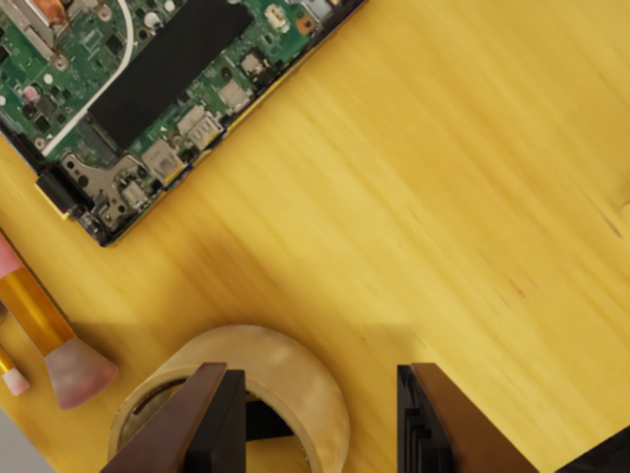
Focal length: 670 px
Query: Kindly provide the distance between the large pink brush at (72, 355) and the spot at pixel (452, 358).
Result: About 0.162 meters.
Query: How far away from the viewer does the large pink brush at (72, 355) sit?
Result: About 0.289 meters.
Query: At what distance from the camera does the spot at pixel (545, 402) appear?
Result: About 0.272 meters.
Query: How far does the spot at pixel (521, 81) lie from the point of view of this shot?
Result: About 0.250 meters.
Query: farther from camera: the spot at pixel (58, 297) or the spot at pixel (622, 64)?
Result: The spot at pixel (58, 297).
